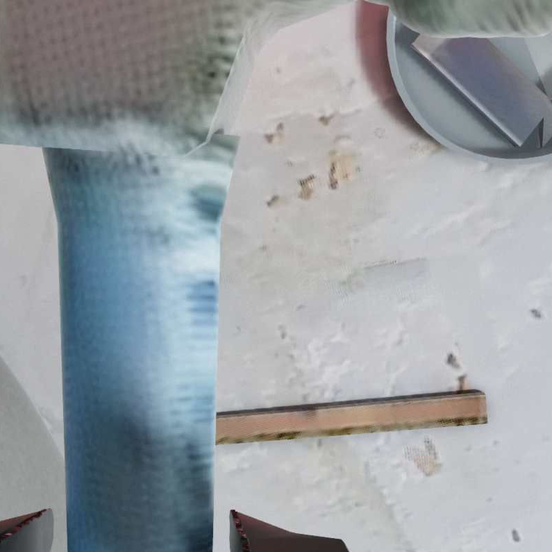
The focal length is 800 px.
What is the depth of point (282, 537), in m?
0.09
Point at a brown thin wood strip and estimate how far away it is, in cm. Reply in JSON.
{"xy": [230, 428], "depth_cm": 62.6}
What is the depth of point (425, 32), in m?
0.10
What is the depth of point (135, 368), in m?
0.10
